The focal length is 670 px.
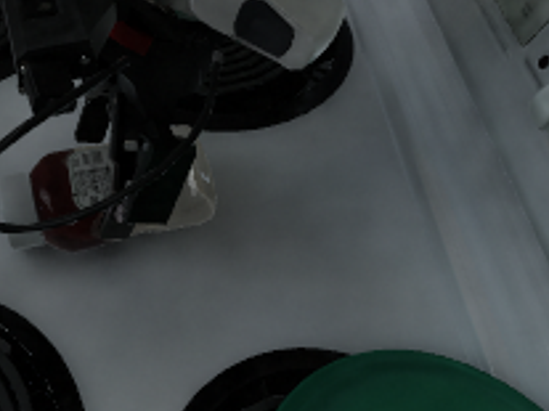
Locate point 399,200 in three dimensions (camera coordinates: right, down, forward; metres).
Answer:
(0.090, -0.006, 0.530)

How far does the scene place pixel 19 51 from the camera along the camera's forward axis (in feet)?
0.885

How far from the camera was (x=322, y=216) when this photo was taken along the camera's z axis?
20.22 inches

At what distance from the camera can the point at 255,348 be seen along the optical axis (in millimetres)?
445

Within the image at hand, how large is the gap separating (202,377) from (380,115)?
27.3 cm

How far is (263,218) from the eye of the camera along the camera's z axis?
50.7cm

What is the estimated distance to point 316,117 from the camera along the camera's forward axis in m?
0.574

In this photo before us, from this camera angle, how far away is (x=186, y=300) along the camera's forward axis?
45.9 cm

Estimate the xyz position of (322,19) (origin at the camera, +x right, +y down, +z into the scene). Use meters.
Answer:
(0.023, -0.093, 0.337)

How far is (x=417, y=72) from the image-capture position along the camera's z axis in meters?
0.607

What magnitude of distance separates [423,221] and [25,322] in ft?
0.956

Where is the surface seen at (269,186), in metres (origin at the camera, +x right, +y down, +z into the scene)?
(-0.006, -0.015, 0.525)

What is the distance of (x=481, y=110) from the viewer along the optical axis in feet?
1.386

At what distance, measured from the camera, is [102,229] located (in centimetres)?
42.5

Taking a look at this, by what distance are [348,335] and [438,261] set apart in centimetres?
9.0
